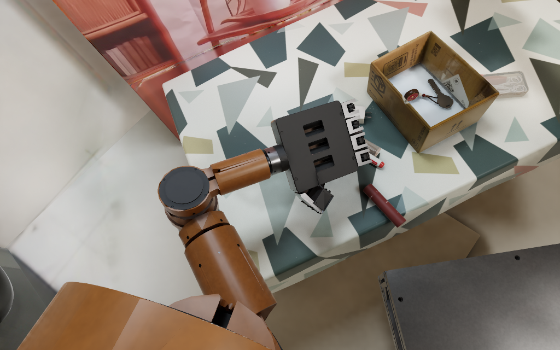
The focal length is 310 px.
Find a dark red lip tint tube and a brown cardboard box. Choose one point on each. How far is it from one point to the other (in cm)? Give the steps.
Dark red lip tint tube: at (396, 217), depth: about 59.6 cm
Brown cardboard box: at (459, 75), depth: about 64.3 cm
Difference in the image plane: about 32.7 cm
Depth difference = 64.3 - 59.6 = 4.7 cm
Distance = sqrt(difference in the image plane^2 + depth difference^2) = sqrt(32.7^2 + 4.7^2) = 33.0 cm
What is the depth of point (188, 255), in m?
0.451
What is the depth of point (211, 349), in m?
0.100
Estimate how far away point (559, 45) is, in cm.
70.8
